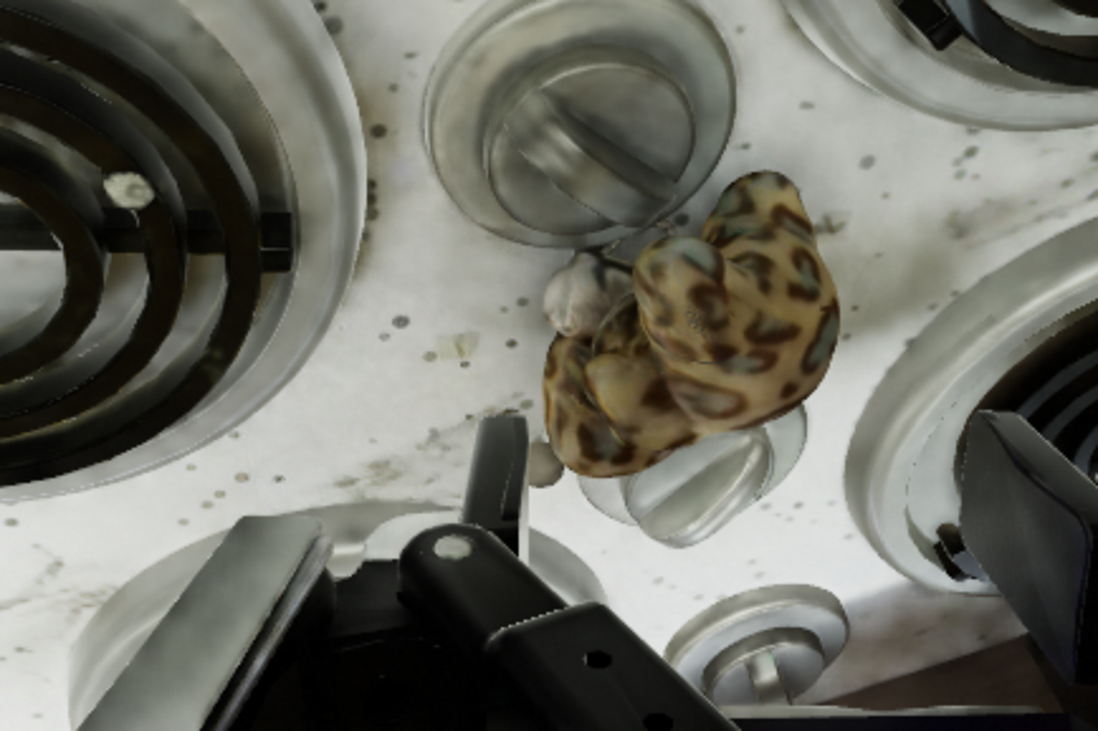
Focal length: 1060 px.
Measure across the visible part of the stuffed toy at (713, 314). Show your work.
Actual size ~ 5.3 cm
Endpoints: (541, 382), (828, 270)
Apparent size = sqrt((828 - 541)**2 + (382 - 270)**2) = 308 px
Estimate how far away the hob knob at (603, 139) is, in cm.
17.5
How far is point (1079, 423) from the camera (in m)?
0.243
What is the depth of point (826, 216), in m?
0.206
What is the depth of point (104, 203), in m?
0.167
